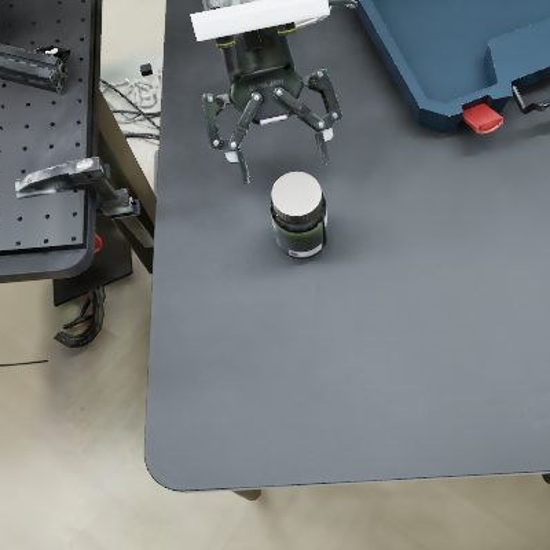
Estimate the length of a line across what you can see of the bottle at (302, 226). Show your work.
Real span ≈ 6.0 cm
Edges: (275, 230), (327, 223)
Span in pixels = √((327 − 275)² + (230 − 223)²) = 52 px
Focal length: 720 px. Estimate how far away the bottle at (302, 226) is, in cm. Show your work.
Distance = focal length × real span / span in pixels = 720 × 6.0 / 52 = 83.1 cm
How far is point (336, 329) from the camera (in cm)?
85.1
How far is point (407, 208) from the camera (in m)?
0.909
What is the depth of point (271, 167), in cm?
92.8
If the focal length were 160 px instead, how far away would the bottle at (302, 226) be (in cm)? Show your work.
Distance = focal length × real span / span in pixels = 160 × 6.0 / 52 = 18.5 cm
